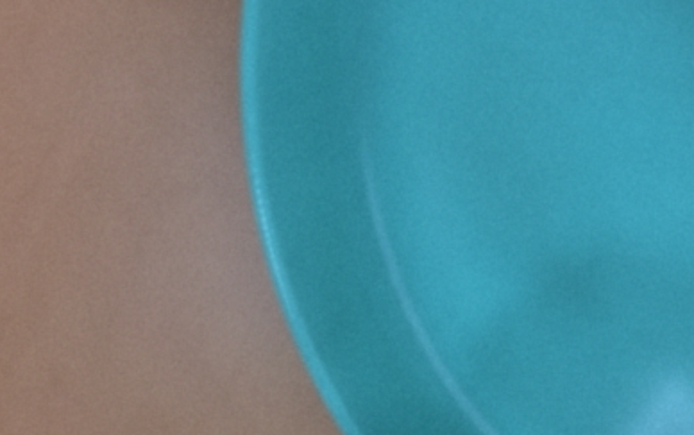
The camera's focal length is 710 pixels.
Prompt: How far from the camera would you say the spot at (306, 307) is, in inches? Tell me briefly.
Response: Somewhere near 4.1 inches.

Prompt: The spot at (242, 228) is it farther from camera than the spot at (326, 192)? (Y/N)
Response: Y

Prompt: What's the distance from my viewpoint to the spot at (72, 341), in inches? Tell me briefly.
Response: Approximately 6.6 inches.

Prompt: Camera-to-spot at (81, 67) range, in inches? Tell me briefly.
Response: 6.3 inches.

Prompt: What's the camera depth reading for the spot at (457, 371), in inches? Tell me briefly.
Response: It's 4.7 inches away.

Prompt: What's the depth of the spot at (269, 52) in this frame, in inches? Tell me briefly.
Response: Its depth is about 4.1 inches.

Prompt: Estimate, in the real 3D scene, the distance from the spot at (72, 341) to the spot at (242, 228). Answer in inches. Tell me briefly.
Response: Close to 1.9 inches.

